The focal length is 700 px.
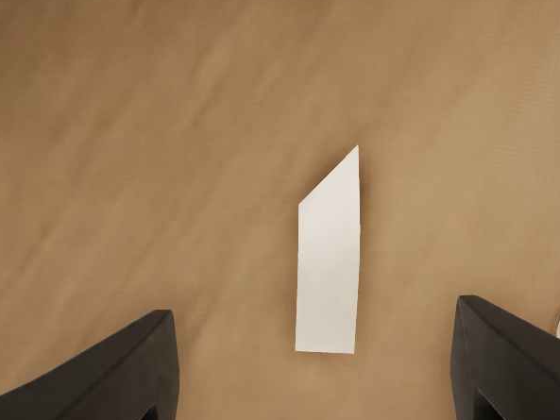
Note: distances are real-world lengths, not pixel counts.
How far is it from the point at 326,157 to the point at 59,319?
2.42 inches

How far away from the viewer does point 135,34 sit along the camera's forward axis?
0.479 ft

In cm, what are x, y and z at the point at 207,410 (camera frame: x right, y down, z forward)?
(-1.4, 3.8, 13.5)

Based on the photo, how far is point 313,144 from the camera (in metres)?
0.141

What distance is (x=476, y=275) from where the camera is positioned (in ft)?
0.444

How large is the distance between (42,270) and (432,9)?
0.095m

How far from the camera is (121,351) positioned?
3.21 inches

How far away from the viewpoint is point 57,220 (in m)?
0.142

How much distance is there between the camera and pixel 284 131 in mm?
141

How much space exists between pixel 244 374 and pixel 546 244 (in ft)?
0.211

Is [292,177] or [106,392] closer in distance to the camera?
[106,392]

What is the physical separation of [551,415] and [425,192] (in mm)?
78

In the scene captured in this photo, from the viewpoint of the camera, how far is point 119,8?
14.7 centimetres

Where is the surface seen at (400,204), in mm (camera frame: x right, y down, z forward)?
(24, -1, 138)

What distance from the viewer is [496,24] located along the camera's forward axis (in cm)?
14.2

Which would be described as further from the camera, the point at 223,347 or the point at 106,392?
the point at 223,347
